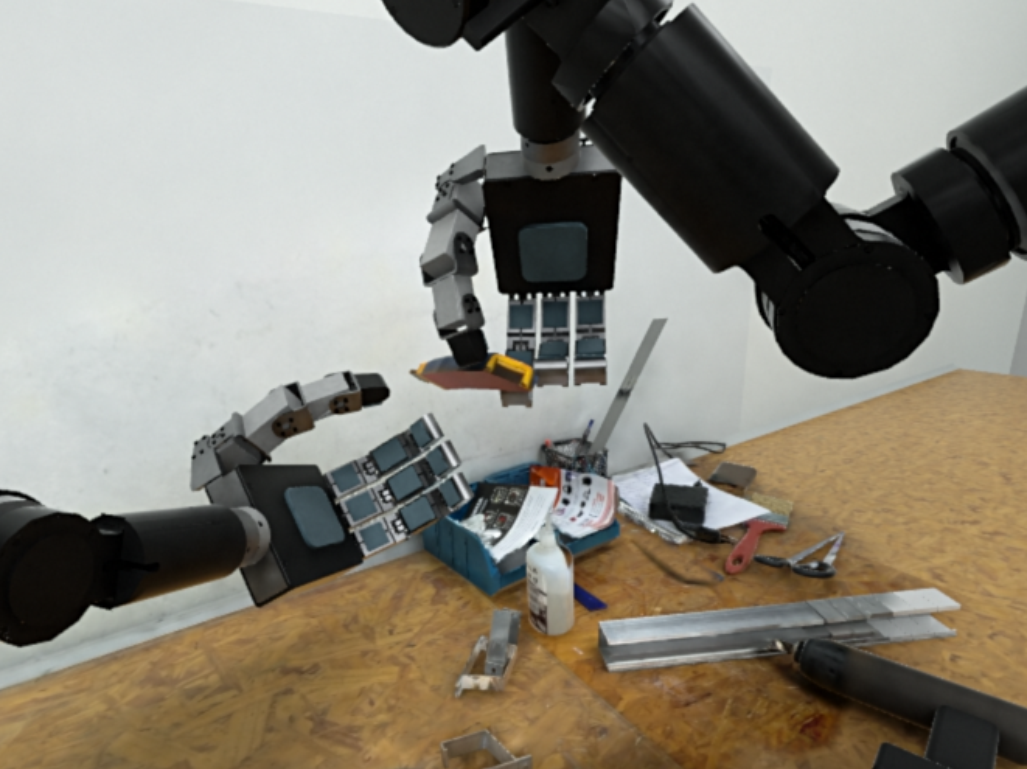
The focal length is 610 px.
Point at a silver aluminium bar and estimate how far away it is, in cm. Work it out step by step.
Pixel: (751, 625)
Endpoints: (598, 647), (801, 627)
Span in pixels = sqrt((801 - 598)**2 + (647 - 627)**2) = 204 px
Physical span ~ 21.7 cm
Depth = focal length * physical span / span in pixels = 610 * 21.7 / 204 = 64.9 cm
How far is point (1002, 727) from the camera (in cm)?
46.1
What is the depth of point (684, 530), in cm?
82.2
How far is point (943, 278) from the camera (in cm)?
148.7
